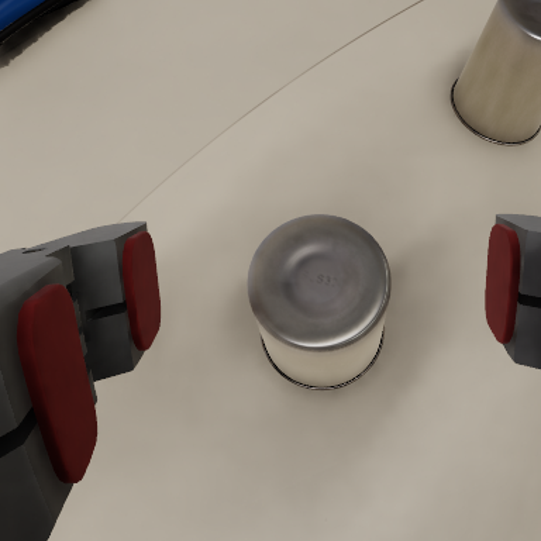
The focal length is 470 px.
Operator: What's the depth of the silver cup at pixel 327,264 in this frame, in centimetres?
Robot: Around 14.9 centimetres.
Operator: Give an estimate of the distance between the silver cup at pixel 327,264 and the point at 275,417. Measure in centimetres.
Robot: Around 9.9 centimetres.
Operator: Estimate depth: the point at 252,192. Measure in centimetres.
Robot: Around 25.3 centimetres.
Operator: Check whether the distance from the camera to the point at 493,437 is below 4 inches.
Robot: No.
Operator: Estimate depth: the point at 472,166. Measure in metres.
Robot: Around 0.244 metres.
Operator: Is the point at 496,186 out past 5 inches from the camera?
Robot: Yes.
